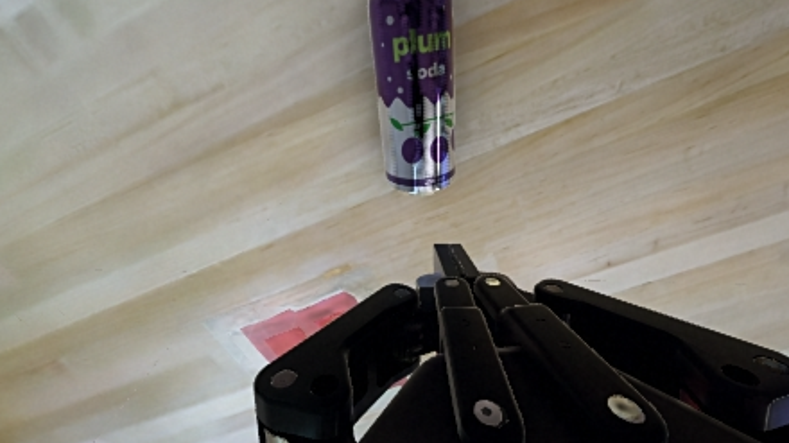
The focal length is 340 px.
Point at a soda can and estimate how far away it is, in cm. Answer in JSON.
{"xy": [422, 27], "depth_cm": 19.4}
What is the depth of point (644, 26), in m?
0.242
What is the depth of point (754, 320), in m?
0.361
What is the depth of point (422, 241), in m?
0.318
